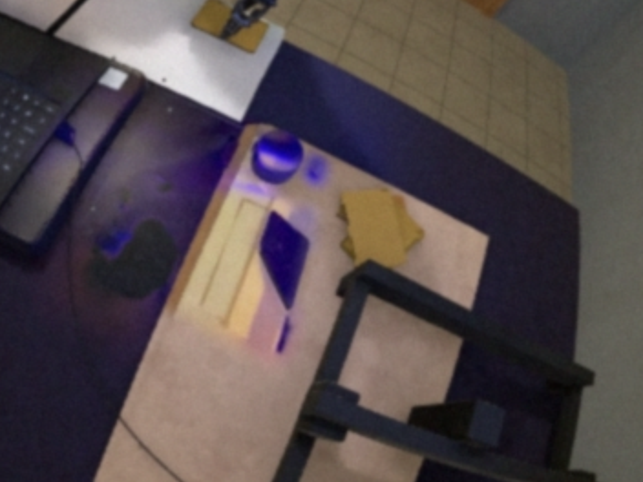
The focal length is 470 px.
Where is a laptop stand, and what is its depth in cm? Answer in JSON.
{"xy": [31, 218], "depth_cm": 45.8}
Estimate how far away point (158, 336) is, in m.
0.472
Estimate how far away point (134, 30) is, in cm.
64.6
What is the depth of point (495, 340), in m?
0.504
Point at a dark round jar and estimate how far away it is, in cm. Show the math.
Pixel: (280, 152)
Edge pixels: (265, 181), (288, 133)
Size in pixels = √((288 − 265)² + (181 − 133)²) = 53 px
Real size ≈ 6.6 cm
Depth = focal length × real size / size in pixels = 470 × 6.6 / 53 = 58.5 cm
